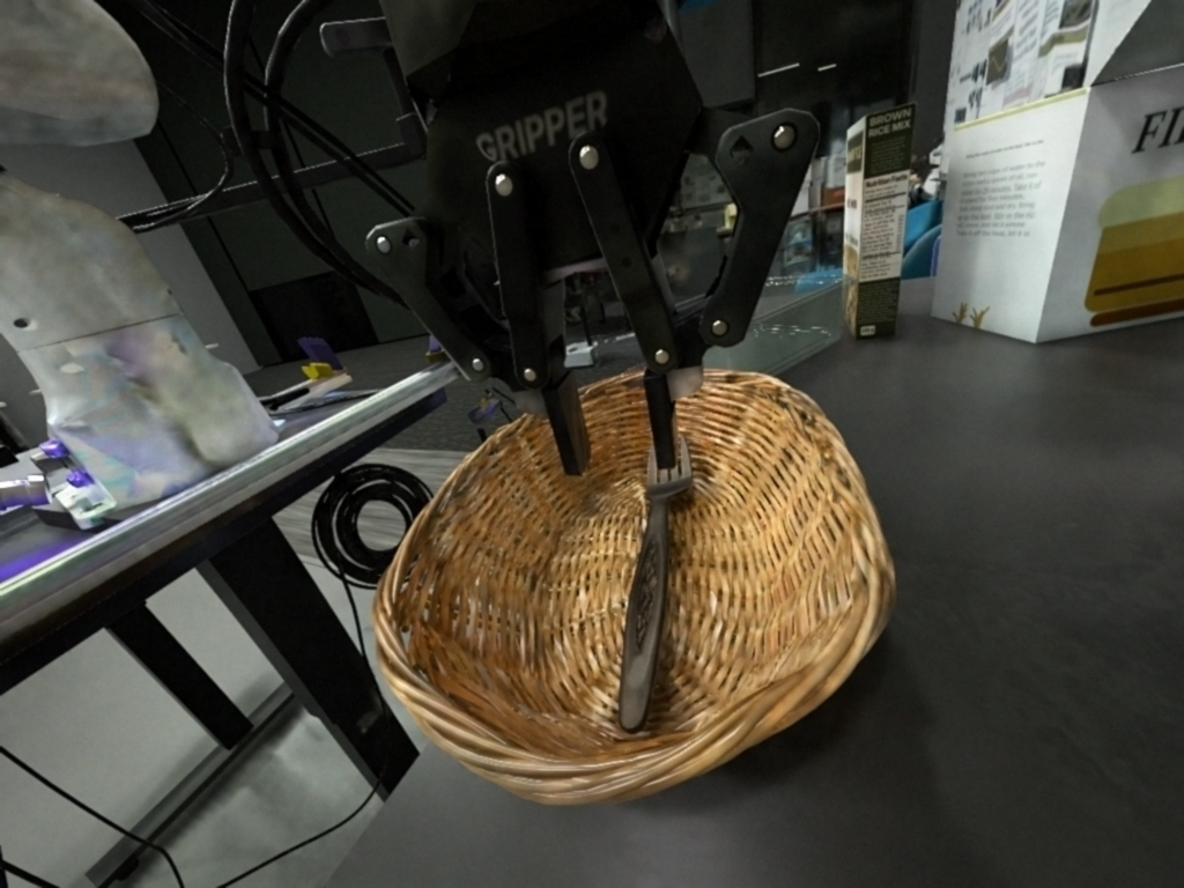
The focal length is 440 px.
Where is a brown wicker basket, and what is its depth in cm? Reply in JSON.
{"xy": [545, 732], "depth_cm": 10.9}
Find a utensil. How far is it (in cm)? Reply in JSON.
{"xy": [644, 592], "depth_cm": 16.4}
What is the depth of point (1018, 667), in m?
0.13
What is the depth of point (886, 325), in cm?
39.6
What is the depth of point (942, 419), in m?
0.26
